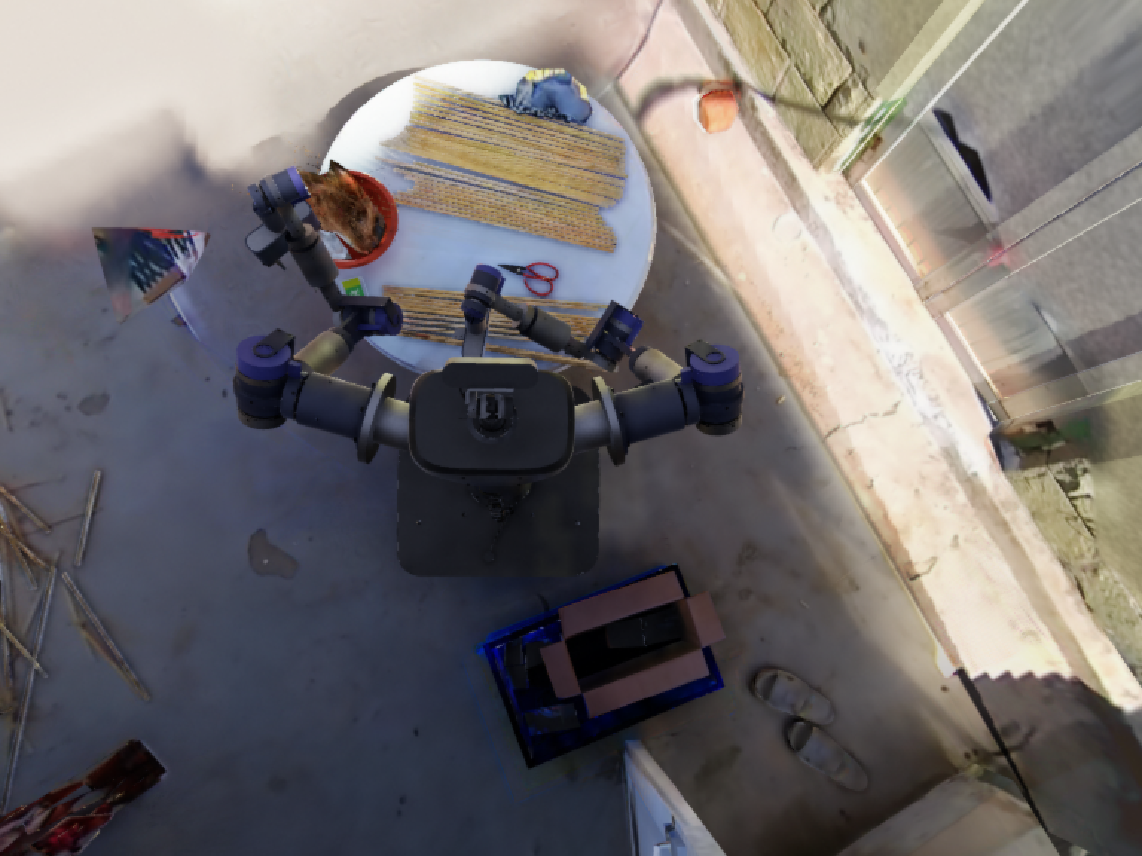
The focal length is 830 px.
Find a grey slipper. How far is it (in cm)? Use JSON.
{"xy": [815, 708], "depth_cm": 271.7}
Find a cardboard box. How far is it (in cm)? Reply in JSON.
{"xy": [672, 662], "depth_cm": 240.6}
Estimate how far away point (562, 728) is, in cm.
263.0
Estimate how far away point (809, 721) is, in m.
2.71
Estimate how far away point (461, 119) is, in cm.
221.9
